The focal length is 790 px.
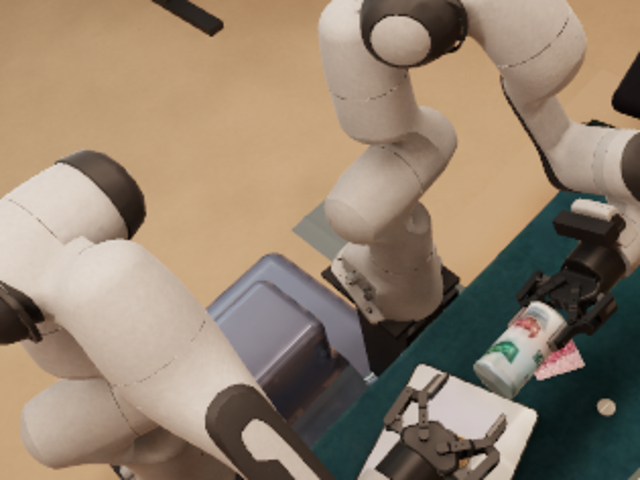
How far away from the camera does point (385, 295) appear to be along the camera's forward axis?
4.488ft

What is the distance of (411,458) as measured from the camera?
0.918 m

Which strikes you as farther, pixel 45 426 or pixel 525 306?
pixel 525 306

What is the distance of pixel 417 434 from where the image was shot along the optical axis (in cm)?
96.2

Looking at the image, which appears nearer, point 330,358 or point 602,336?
point 602,336

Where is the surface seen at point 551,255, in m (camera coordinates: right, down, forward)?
(0.439, 0.029, 1.461)

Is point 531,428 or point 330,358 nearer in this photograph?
point 531,428

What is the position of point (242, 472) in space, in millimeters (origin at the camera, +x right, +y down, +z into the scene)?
(-70, 214, 724)

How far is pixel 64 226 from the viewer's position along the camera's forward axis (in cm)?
74.3

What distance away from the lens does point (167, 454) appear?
1099mm

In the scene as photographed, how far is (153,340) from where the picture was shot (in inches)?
27.83

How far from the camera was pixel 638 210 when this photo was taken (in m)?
1.057

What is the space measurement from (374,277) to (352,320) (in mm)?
478

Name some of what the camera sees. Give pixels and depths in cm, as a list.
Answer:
- food can [523,340]: 100.4 cm

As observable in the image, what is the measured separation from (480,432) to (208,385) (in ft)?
2.263

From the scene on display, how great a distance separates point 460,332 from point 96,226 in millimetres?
805

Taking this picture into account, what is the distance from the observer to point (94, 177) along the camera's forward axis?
0.769 m

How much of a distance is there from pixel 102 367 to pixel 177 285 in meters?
0.098
